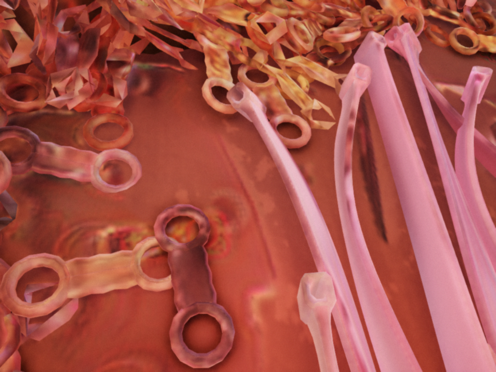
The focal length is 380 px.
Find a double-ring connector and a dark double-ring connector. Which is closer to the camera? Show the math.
Double-ring connector: at (223, 73), depth ≈ 18.6 cm
Dark double-ring connector: at (194, 297), depth ≈ 12.7 cm
Comparison: 12.7 < 18.6
Closer to the camera: dark double-ring connector
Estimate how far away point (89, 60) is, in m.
0.173
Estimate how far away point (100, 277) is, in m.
0.127
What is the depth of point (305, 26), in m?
0.215
